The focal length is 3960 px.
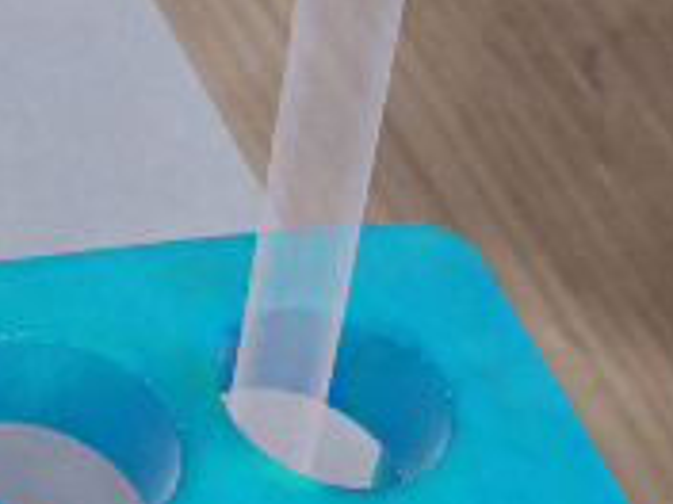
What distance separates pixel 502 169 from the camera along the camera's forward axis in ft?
1.438

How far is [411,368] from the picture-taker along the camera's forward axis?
299mm

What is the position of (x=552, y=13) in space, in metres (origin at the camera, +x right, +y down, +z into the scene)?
(0.025, -0.028, 0.462)

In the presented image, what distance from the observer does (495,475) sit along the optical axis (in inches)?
11.44

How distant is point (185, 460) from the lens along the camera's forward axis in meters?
0.284

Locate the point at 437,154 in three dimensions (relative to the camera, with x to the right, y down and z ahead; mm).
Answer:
(11, -11, 438)

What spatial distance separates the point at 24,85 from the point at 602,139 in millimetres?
66

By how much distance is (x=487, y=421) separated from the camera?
0.294 m

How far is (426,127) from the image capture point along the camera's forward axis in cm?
44.1

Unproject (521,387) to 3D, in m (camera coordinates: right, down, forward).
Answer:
(0.014, 0.010, 0.298)

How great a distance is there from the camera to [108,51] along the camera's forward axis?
0.436m

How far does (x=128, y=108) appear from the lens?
430 mm

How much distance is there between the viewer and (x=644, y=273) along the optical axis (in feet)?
1.414
